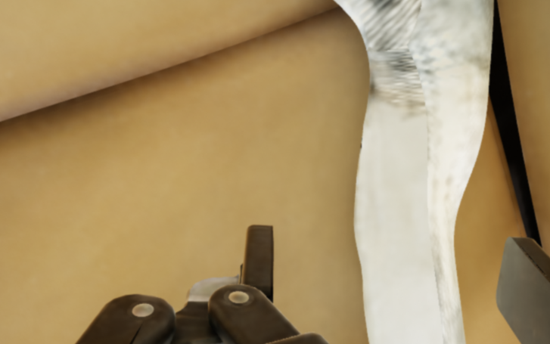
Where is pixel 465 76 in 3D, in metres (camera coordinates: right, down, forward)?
(0.068, -0.034, 0.214)

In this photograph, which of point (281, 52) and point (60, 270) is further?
point (281, 52)

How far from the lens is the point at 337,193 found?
0.253 metres

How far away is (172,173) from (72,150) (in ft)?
0.125

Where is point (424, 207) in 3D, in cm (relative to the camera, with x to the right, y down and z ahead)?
(5.2, 1.2, 20.9)

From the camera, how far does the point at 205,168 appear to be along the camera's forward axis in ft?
0.768

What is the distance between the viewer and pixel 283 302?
0.805ft

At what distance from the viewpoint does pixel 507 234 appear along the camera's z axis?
30.0 centimetres

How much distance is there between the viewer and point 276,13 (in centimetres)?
24.3

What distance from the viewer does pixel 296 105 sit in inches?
9.68

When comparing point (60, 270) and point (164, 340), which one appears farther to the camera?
point (60, 270)

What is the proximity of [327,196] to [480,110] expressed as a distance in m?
0.071

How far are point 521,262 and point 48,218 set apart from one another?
16.0 centimetres

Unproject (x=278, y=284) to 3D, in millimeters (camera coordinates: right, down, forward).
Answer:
(1, 46, 244)

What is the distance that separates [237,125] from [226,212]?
0.035m

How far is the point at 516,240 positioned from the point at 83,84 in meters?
0.159

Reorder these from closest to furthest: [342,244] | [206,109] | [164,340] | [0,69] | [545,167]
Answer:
1. [164,340]
2. [0,69]
3. [206,109]
4. [342,244]
5. [545,167]

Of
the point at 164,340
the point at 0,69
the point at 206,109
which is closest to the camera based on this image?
the point at 164,340

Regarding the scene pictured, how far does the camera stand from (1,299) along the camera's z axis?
0.212m

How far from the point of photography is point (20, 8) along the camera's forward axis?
8.15 inches

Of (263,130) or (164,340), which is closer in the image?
(164,340)

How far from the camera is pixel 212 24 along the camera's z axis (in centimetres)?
23.3
